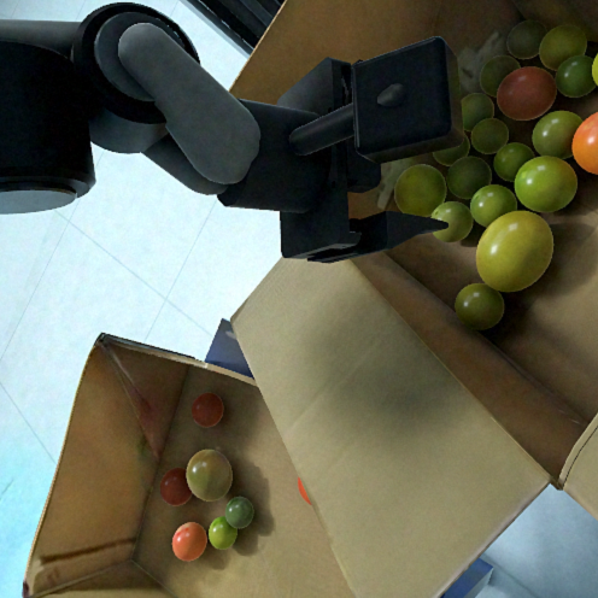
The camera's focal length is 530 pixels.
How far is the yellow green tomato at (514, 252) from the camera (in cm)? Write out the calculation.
Physical size ≈ 6.1 cm
Opposite edges: (514, 211), (514, 291)
Size in the image = 291 - 211 = 80 px
Depth = focal length × physical size / size in the image = 530 × 6.1 / 80 = 40.4 cm
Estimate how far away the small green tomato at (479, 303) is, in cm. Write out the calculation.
Physical size ≈ 3.7 cm
Opposite edges: (479, 283), (479, 330)
Size in the image = 330 - 283 = 47 px
Depth = focal length × physical size / size in the image = 530 × 3.7 / 47 = 41.7 cm
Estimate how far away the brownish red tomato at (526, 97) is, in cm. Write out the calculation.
Physical size ≈ 4.3 cm
Opposite edges: (526, 67), (526, 120)
Size in the image = 120 - 67 = 53 px
Depth = focal length × physical size / size in the image = 530 × 4.3 / 53 = 43.0 cm
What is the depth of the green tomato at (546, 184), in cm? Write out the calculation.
Physical size ≈ 4.3 cm
Opposite edges: (546, 155), (546, 211)
Size in the image = 211 - 155 = 56 px
Depth = focal length × physical size / size in the image = 530 × 4.3 / 56 = 40.7 cm
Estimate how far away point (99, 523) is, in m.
0.658
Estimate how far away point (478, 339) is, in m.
0.424
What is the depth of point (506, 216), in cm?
40.9
